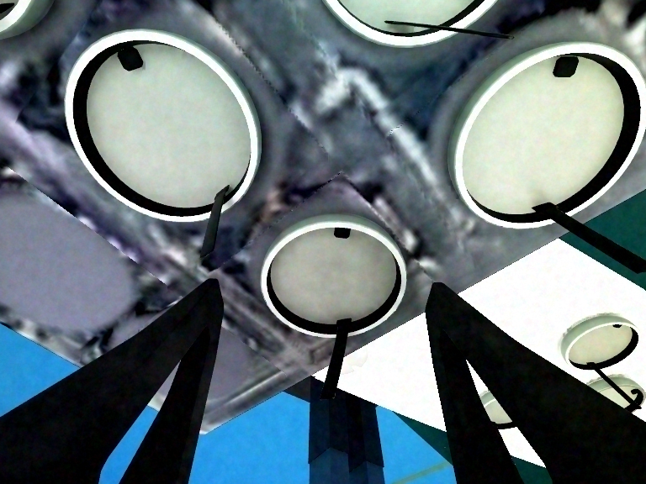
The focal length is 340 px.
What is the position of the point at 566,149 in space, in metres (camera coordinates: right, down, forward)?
(0.067, -0.025, 0.094)

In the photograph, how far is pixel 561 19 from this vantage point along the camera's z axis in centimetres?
8.2

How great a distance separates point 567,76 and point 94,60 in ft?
0.368

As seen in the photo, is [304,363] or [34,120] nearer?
[34,120]

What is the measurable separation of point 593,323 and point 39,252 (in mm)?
295

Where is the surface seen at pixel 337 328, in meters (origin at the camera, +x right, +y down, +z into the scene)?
(0.005, 0.031, 0.121)

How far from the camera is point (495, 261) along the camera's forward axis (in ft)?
0.376

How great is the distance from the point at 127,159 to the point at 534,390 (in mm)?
109

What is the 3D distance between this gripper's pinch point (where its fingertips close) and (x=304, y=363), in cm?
4.4

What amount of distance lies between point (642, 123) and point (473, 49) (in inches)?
1.85

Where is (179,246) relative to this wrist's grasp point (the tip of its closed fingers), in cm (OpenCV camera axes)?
(-4.8, -1.6, 0.2)

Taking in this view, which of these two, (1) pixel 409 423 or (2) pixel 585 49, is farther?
(1) pixel 409 423

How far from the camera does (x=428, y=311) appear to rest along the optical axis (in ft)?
0.366

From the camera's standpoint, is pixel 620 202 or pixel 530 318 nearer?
pixel 620 202

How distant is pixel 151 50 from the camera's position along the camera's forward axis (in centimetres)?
8.1

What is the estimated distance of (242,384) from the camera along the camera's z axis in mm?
151

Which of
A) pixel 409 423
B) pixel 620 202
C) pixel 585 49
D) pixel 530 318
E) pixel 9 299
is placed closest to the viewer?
pixel 585 49

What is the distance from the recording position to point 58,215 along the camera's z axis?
108mm

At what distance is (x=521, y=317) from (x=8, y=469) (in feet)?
0.826

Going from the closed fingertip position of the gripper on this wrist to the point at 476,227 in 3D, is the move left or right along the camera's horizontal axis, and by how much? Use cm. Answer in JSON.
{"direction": "right", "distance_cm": 4.9}

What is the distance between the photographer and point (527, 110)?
88mm

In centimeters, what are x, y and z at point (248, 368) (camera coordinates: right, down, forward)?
(-3.2, 5.4, 14.6)

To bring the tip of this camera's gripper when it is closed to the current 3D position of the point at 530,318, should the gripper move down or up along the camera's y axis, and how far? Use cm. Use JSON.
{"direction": "down", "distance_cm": 3.4}

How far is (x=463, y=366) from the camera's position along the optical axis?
0.319 feet

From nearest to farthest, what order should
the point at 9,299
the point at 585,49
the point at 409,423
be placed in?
1. the point at 585,49
2. the point at 9,299
3. the point at 409,423

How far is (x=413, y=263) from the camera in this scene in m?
0.118

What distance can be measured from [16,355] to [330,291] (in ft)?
6.069
